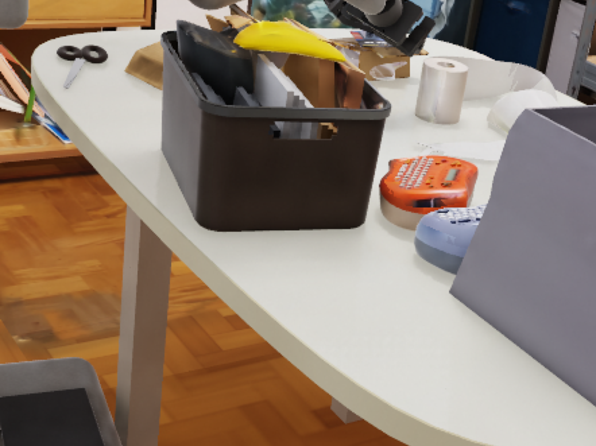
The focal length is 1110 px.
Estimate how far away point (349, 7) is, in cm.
167.6
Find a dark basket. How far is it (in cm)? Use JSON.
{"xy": [260, 166], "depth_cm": 124.8}
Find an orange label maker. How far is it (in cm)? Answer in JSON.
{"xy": [430, 185], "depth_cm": 136.0}
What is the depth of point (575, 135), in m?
1.07
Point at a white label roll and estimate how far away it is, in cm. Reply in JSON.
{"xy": [453, 74], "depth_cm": 171.7}
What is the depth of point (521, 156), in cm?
111.7
